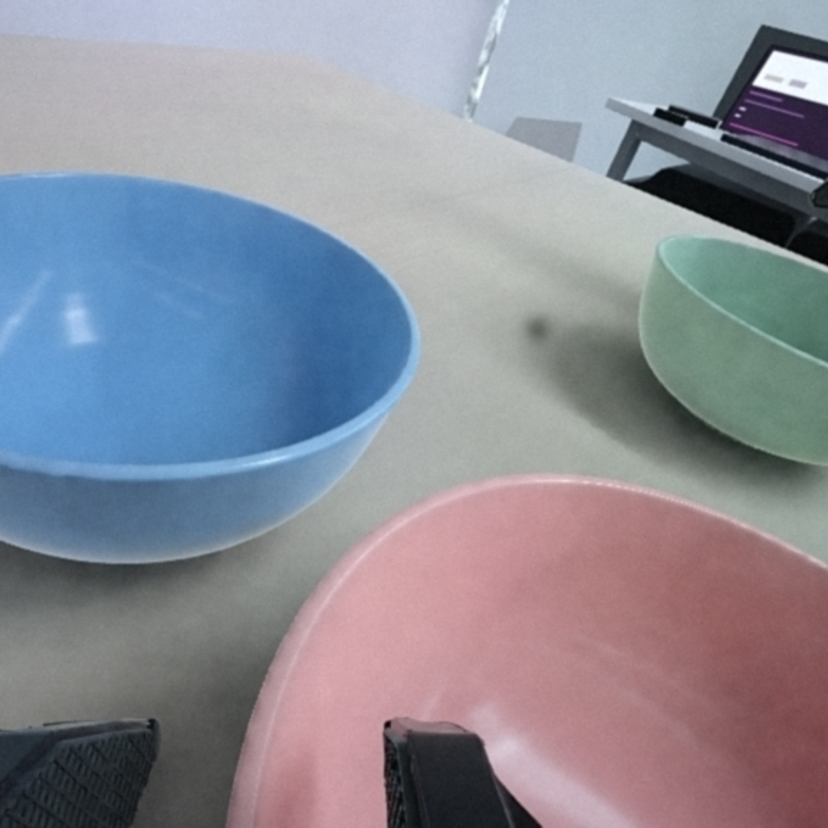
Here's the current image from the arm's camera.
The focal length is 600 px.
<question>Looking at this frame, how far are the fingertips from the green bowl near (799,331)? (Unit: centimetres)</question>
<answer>About 32.7cm straight-line.</answer>
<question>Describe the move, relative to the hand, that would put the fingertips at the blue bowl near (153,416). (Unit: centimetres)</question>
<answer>That's 5.3cm to the left, 4.3cm up and 9.8cm forward.</answer>
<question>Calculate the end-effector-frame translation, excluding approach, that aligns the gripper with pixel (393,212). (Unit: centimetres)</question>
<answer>3.2cm to the right and 17.5cm up in the gripper frame.</answer>
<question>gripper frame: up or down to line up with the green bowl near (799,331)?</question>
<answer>For pointing at the green bowl near (799,331), the required vertical shift in the gripper frame is up.</answer>
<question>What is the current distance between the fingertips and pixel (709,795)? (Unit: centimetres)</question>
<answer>That's about 9.7cm.</answer>
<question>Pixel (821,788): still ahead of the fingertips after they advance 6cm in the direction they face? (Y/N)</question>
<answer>N.</answer>
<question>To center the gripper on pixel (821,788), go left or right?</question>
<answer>That's right.</answer>
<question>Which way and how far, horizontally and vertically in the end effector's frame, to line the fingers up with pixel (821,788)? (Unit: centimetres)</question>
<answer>The in-plane displacement from the gripper axis to pixel (821,788) amounts to 10.0cm to the right and 2.9cm down.</answer>
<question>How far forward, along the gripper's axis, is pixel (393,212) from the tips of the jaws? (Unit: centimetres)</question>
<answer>Around 30.6cm forward.</answer>
